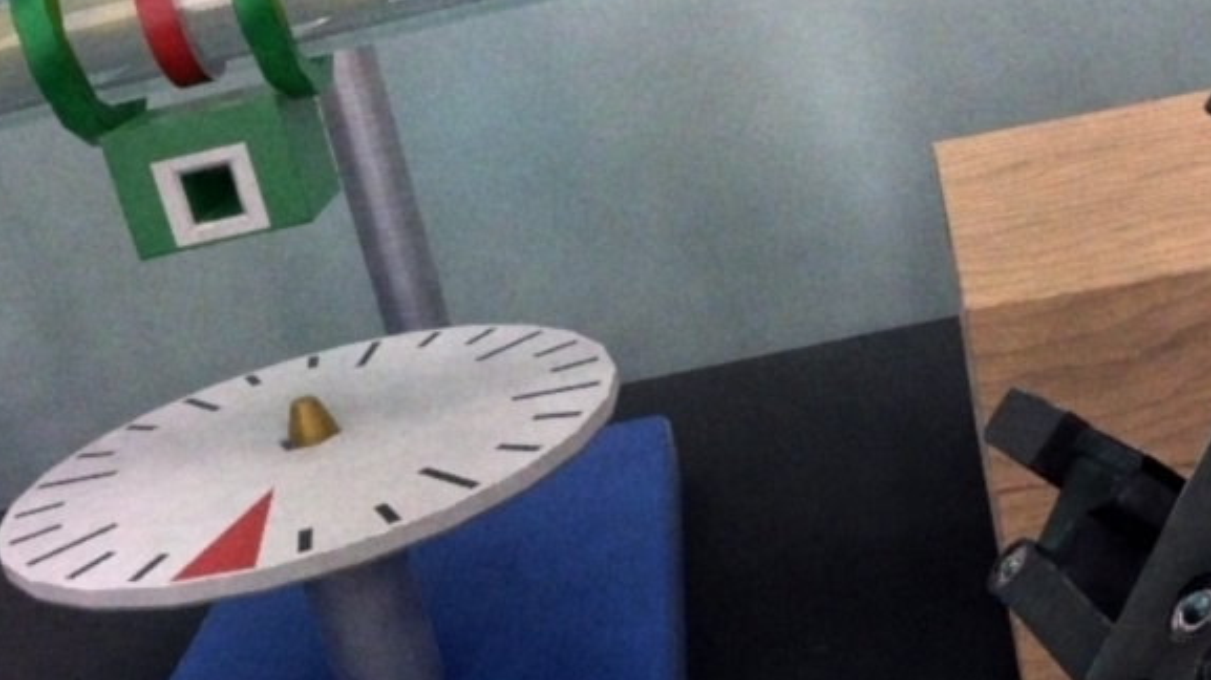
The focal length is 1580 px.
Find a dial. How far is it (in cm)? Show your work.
Position in the image: (389, 490)
Edges: (0, 556), (618, 379)
Apparent span = √((618 − 0)² + (556 − 379)²) = 643 px
True span ≈ 10.8 cm
Depth = focal length × true span / apparent span = 1580 × 10.8 / 643 = 26.5 cm
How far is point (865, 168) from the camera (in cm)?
49.2
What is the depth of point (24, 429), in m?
0.536
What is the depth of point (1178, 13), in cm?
47.2
